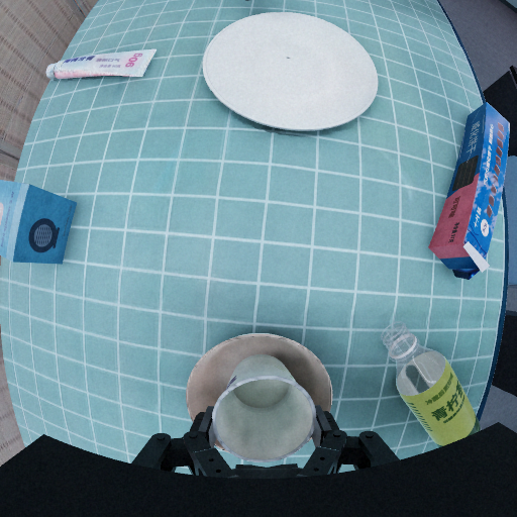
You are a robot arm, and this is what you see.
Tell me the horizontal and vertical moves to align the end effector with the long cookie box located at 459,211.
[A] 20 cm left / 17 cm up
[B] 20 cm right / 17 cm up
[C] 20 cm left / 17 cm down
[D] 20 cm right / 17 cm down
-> B
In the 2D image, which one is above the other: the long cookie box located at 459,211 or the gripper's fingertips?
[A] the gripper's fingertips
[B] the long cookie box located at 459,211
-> B
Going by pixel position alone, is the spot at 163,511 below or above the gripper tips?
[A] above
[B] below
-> B
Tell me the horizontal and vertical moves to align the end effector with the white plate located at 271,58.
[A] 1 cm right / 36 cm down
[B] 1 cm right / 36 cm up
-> B
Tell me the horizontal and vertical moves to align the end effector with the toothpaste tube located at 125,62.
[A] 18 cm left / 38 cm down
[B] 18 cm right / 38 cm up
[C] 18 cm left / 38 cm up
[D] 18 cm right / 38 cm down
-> C
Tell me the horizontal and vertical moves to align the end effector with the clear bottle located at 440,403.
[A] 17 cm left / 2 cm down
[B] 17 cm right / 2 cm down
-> B
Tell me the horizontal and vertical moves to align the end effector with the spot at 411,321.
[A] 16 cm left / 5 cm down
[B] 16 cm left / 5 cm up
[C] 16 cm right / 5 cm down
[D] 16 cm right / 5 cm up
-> D
